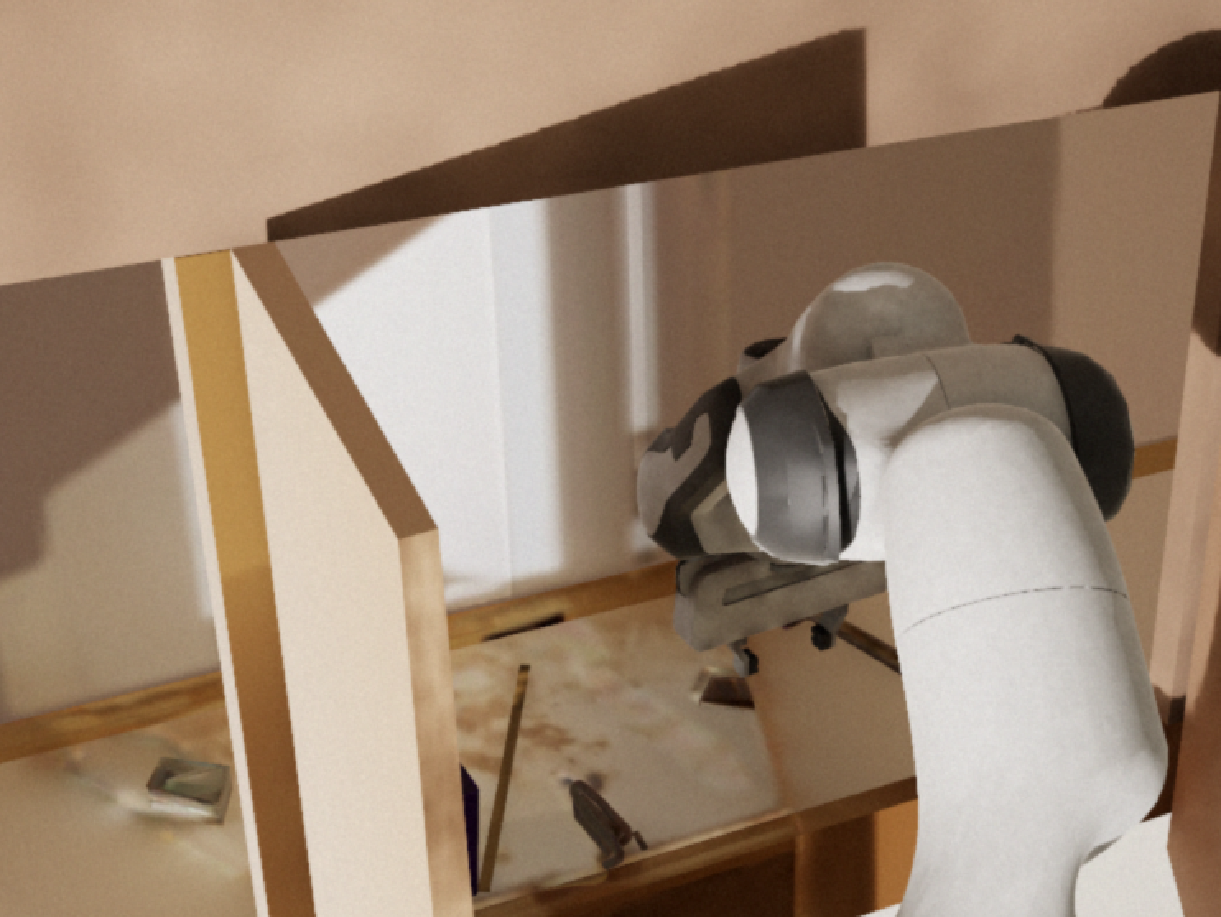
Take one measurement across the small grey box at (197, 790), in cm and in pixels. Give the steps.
Actual size ≈ 6.8 cm
Edge pixels: (149, 780), (230, 798)
Size in pixels = √((230 - 149)² + (798 - 780)²) = 83 px
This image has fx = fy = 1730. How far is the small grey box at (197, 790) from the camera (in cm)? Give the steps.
Depth = focal length · actual size / size in pixels = 1730 · 6.8 / 83 = 141.7 cm
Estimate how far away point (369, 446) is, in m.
0.742
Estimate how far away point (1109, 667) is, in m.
0.753
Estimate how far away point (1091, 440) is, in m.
0.895
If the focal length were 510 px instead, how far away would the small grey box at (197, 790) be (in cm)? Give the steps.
Depth = focal length · actual size / size in pixels = 510 · 6.8 / 83 = 41.8 cm
